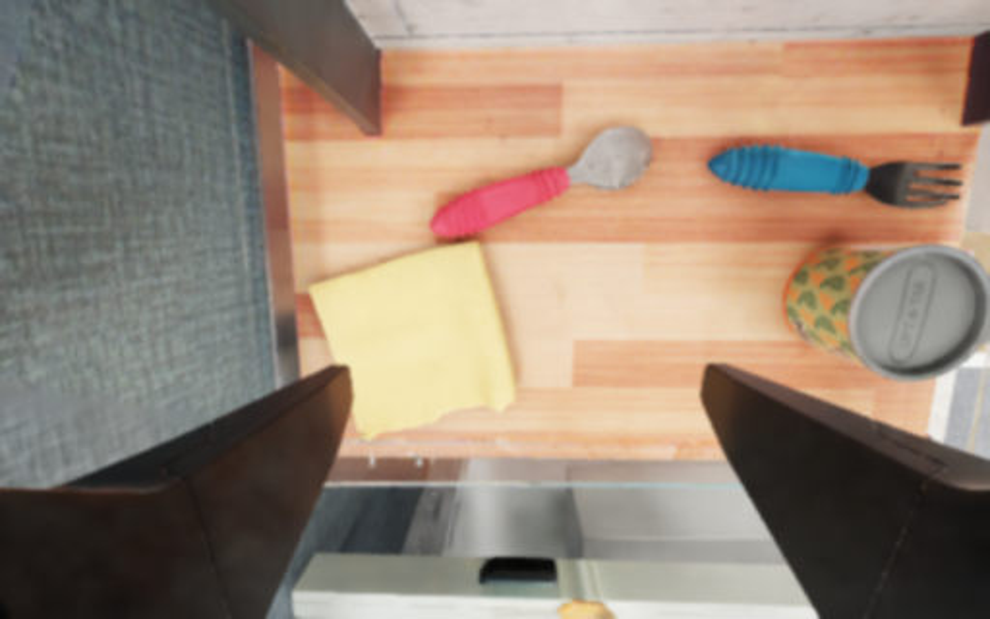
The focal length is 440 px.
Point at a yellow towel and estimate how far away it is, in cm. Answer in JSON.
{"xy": [426, 312], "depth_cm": 26.7}
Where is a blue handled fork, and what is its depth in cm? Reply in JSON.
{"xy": [753, 163], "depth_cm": 24.2}
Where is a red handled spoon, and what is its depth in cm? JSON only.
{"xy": [606, 153], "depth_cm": 24.4}
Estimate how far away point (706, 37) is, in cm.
24.0
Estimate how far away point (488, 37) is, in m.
0.239
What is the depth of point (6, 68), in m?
0.146
